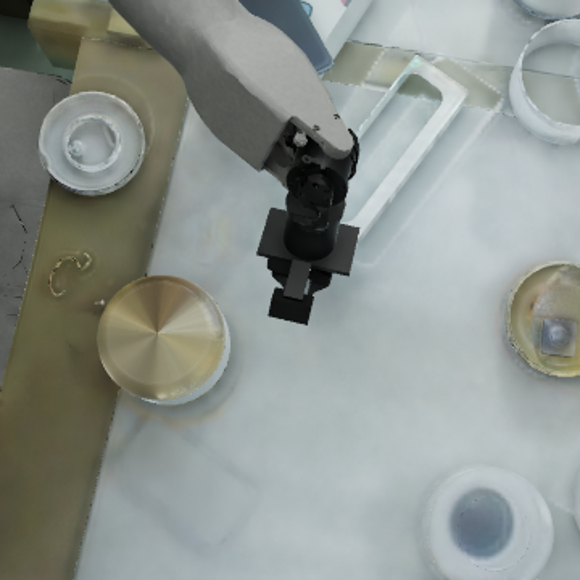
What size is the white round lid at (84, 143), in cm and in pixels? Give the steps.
True size ≈ 13.3 cm
Edges: (37, 143), (145, 143)
Apparent size = 145 − 37 = 108 px
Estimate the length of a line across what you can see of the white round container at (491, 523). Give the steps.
True size ≈ 13.8 cm
Edges: (428, 523), (552, 523)
Apparent size = 552 − 428 = 124 px
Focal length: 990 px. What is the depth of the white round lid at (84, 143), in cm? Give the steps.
Depth = focal length × true size ÷ apparent size = 990 × 13.3 ÷ 108 = 121.9 cm
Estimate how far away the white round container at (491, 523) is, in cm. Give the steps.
Depth = focal length × true size ÷ apparent size = 990 × 13.8 ÷ 124 = 110.2 cm
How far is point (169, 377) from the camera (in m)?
1.074
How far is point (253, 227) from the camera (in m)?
1.237
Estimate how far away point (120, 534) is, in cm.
116.4
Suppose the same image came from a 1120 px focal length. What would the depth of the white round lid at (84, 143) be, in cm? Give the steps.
Depth = focal length × true size ÷ apparent size = 1120 × 13.3 ÷ 108 = 137.9 cm
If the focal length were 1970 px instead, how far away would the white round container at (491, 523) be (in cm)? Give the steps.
Depth = focal length × true size ÷ apparent size = 1970 × 13.8 ÷ 124 = 219.2 cm
